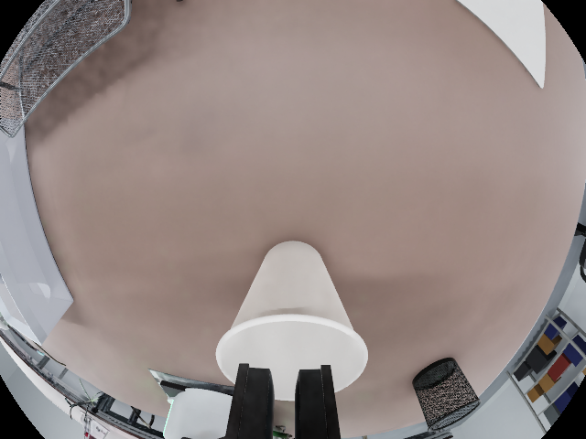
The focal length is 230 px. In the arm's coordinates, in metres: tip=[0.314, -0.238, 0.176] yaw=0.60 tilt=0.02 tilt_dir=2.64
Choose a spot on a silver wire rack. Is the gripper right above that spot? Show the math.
Silver wire rack: at (124, 22)
Going straight down, the gripper lands at: (289, 275)
Offset right in the image ≈ -0.118 m
Offset up in the image ≈ 0.216 m
Image right, in the arm's axes = (cos(yaw), sin(yaw)) = (cos(0.60), sin(0.60)) = (0.825, 0.565)
Image up, in the arm's axes = (-sin(yaw), cos(yaw)) = (-0.565, 0.825)
Move = offset right × image right + offset up × image up = -0.118 × (0.825, 0.565) + 0.216 × (-0.565, 0.825) = (-0.219, 0.112) m
New position = tip + move = (0.314, -0.238) + (-0.219, 0.112) = (0.095, -0.126) m
Distance to move = √((-0.219)² + 0.112²) = 0.246 m
Lined up (within 0.02 m)? 0.246 ≥ 0.02, so no
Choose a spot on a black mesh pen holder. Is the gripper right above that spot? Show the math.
Black mesh pen holder: at (428, 369)
Going straight down, the gripper lands at: (289, 275)
Offset right in the image ≈ 0.211 m
Offset up in the image ≈ -0.188 m
Image right, in the arm's axes = (cos(yaw), sin(yaw)) = (cos(0.60), sin(0.60)) = (0.825, 0.565)
Image up, in the arm's axes = (-sin(yaw), cos(yaw)) = (-0.565, 0.825)
Move = offset right × image right + offset up × image up = 0.211 × (0.825, 0.565) + (-0.188) × (-0.565, 0.825) = (0.280, -0.036) m
New position = tip + move = (0.314, -0.238) + (0.280, -0.036) = (0.594, -0.274) m
Distance to move = √(0.280² + (-0.036)²) = 0.282 m
Lined up (within 0.02 m)? 0.282 ≥ 0.02, so no
